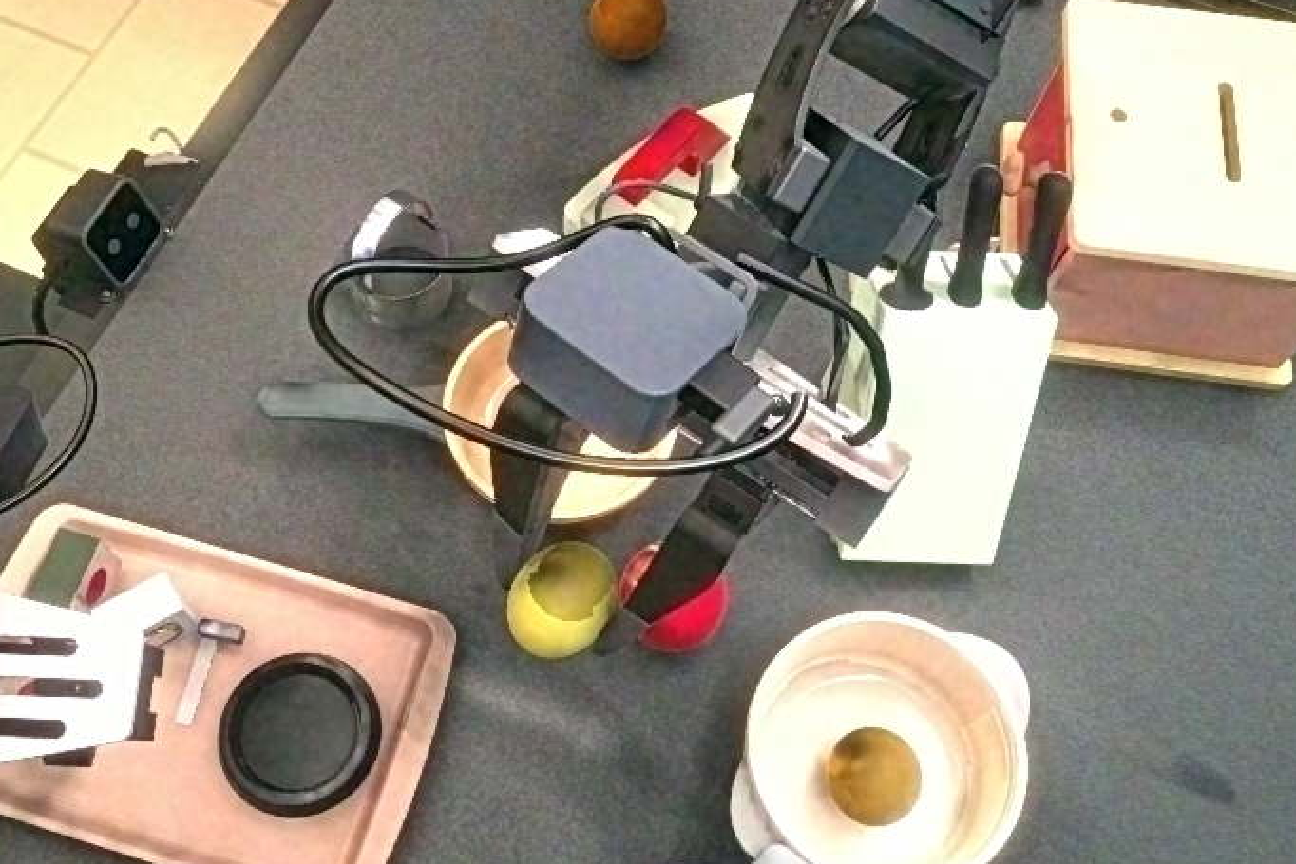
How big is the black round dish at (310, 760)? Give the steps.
Physical size: about 7.3 cm
Edge pixels: (299, 653), (299, 818)
Size in pixels = 818 - 653 = 165 px
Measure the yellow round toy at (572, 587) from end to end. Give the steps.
Physical size: about 4.3 cm
Edge pixels: (518, 642), (604, 556)
Size in pixels = sqrt((604 - 518)^2 + (642 - 556)^2) = 122 px
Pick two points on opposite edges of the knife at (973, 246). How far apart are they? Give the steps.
Physical size: about 6.0 cm
Edge pixels: (961, 307), (990, 165)
Size in pixels = sqrt((990 - 961)^2 + (307 - 165)^2) = 145 px
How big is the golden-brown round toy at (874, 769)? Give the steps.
Physical size: about 4.1 cm
Edge pixels: (874, 727), (874, 826)
Size in pixels = 826 - 727 = 99 px
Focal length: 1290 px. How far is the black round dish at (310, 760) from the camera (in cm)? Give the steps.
Distance = focal length * physical size / size in pixels = 1290 * 7.3 / 165 = 57.1 cm
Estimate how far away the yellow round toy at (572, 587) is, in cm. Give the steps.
Distance = focal length * physical size / size in pixels = 1290 * 4.3 / 122 = 45.5 cm
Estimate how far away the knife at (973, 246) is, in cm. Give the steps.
Distance = focal length * physical size / size in pixels = 1290 * 6.0 / 145 = 53.4 cm
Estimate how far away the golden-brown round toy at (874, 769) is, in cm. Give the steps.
Distance = focal length * physical size / size in pixels = 1290 * 4.1 / 99 = 53.4 cm
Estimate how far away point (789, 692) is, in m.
0.605
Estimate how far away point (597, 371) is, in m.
0.313
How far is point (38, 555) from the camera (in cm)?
61.8
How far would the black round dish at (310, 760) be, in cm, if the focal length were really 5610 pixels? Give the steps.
Distance = focal length * physical size / size in pixels = 5610 * 7.3 / 165 = 248.2 cm
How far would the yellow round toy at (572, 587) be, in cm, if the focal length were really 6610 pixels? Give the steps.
Distance = focal length * physical size / size in pixels = 6610 * 4.3 / 122 = 233.0 cm
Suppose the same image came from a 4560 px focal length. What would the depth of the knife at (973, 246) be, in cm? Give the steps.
Distance = focal length * physical size / size in pixels = 4560 * 6.0 / 145 = 188.7 cm
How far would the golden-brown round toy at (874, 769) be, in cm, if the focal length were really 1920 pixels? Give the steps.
Distance = focal length * physical size / size in pixels = 1920 * 4.1 / 99 = 79.5 cm
